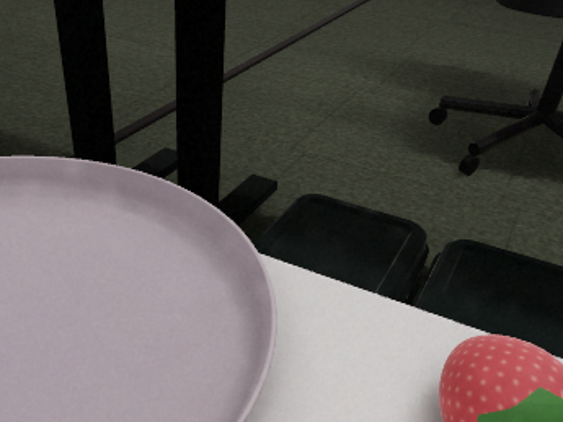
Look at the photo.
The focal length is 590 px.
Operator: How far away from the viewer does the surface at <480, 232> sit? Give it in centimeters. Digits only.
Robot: 151.2
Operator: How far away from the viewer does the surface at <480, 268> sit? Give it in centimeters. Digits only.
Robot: 110.1
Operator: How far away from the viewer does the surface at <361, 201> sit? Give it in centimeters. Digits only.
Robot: 159.6
